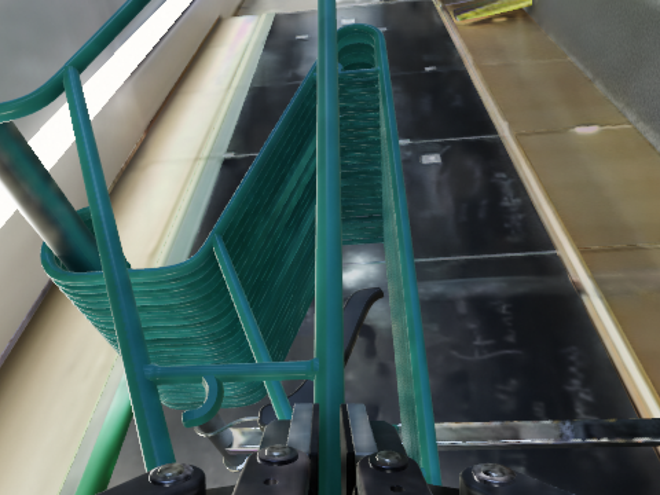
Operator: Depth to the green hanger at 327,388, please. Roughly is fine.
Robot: Approximately 16 cm
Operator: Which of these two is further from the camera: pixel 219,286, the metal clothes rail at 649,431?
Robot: The metal clothes rail at 649,431
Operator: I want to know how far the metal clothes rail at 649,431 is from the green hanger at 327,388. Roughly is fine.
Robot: Approximately 62 cm
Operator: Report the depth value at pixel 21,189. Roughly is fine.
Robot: Approximately 31 cm
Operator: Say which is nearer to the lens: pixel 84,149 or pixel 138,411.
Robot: Pixel 138,411
